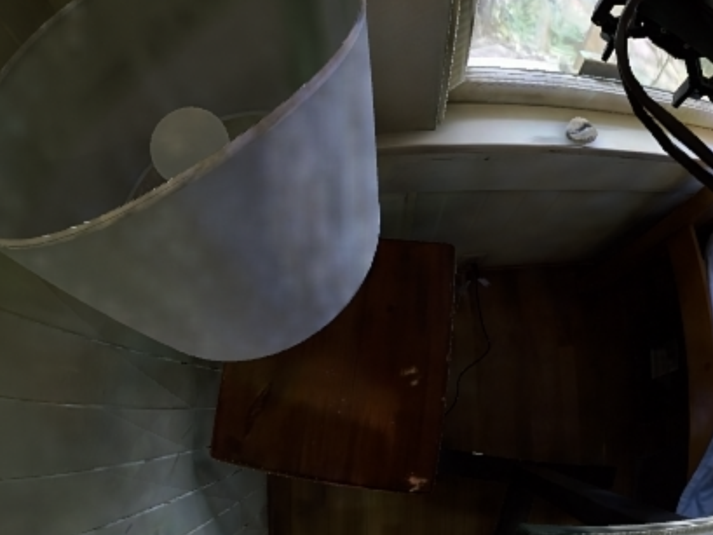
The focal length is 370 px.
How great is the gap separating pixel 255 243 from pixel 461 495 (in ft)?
3.515

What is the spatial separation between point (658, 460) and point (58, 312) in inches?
60.45

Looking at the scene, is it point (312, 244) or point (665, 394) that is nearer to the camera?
point (312, 244)

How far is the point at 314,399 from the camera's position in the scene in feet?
1.796

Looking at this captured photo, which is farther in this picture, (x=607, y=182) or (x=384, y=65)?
(x=607, y=182)

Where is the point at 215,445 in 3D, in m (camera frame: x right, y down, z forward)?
(-0.228, 0.296, 0.527)

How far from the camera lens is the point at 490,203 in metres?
0.724

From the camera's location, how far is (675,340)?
931 millimetres

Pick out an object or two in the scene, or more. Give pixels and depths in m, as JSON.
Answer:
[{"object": "table lamp", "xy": [110, 88], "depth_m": 0.260}]

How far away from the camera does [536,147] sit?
476mm

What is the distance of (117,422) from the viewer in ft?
1.218

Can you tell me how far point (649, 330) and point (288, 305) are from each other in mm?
1283

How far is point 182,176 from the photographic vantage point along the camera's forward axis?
0.098 meters

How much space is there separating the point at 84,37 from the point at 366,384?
56.5 centimetres

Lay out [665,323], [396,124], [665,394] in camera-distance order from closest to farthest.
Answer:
1. [396,124]
2. [665,394]
3. [665,323]

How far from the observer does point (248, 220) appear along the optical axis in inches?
5.30

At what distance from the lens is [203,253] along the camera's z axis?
0.439ft

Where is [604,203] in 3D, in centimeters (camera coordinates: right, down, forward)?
(57.5, -14.4, 71.0)
